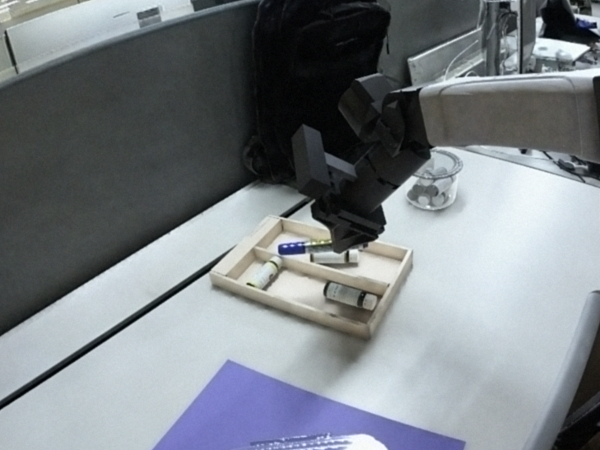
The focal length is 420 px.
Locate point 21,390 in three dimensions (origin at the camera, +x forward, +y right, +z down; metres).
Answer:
(0.527, -0.430, 0.270)

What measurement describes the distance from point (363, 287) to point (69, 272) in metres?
0.530

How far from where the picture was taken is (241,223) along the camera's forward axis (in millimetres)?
841

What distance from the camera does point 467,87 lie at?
31.3 cm

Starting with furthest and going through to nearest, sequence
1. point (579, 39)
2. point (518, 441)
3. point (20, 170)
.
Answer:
point (579, 39) → point (20, 170) → point (518, 441)

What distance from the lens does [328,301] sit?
24.81 inches

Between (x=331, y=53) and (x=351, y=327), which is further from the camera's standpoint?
(x=331, y=53)

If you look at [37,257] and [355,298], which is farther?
[37,257]

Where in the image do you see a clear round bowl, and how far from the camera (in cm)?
[417, 195], 78.8 cm

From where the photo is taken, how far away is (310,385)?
511mm

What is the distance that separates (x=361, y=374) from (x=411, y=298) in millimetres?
155

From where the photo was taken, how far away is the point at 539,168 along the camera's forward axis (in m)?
0.866

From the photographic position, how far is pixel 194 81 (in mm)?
778

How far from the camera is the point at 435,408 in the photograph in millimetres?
457

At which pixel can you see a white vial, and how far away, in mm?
[350,298], 603 mm

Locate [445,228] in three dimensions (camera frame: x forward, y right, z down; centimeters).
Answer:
(74.0, 26.6, 0.8)

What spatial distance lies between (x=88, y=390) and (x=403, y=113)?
548 mm

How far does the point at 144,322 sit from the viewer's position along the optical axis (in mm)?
633

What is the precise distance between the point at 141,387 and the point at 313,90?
2.045ft
